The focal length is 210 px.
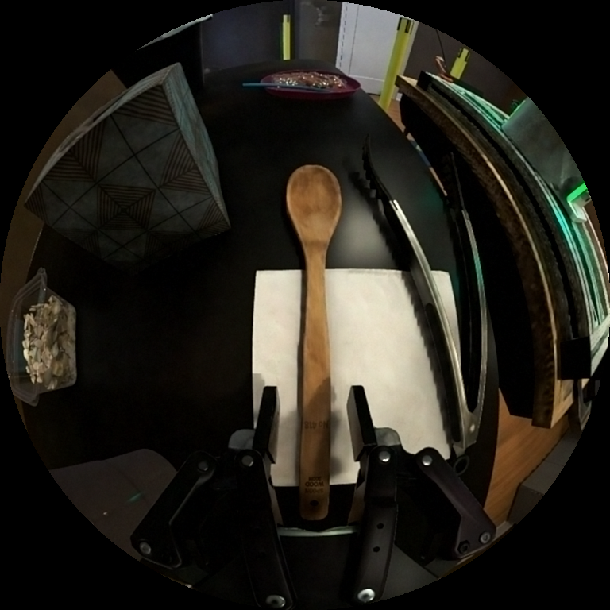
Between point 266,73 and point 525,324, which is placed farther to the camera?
point 266,73

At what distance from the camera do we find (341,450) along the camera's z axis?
124 mm

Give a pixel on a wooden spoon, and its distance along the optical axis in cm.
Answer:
[322,187], 16.6 cm

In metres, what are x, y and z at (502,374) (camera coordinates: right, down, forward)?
(0.249, 0.088, 0.172)

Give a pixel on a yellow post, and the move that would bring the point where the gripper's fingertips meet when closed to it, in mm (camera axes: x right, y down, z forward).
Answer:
(385,103), offset (465, -1224, 648)

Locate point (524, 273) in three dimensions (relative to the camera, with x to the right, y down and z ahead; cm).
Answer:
(22.0, -3.1, 12.6)

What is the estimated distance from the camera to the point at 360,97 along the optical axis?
0.800ft

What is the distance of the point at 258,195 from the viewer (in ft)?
0.57

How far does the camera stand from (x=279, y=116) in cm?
21.5

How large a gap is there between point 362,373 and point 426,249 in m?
0.12

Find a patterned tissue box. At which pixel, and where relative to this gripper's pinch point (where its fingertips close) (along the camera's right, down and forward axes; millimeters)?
(98, 190), offset (-120, -115, -48)

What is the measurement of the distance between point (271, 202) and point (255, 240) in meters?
0.04

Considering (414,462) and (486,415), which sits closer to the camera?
(414,462)

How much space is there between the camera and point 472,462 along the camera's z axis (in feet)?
0.38

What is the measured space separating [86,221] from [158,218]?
2.16 inches

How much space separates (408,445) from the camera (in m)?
0.12

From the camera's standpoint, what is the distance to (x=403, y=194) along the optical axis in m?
0.18

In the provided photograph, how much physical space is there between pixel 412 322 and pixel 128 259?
23.8 cm

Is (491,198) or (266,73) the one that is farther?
(266,73)

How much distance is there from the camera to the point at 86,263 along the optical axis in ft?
0.53

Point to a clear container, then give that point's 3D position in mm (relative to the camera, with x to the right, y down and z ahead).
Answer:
[67,322], at (-264, 20, 124)
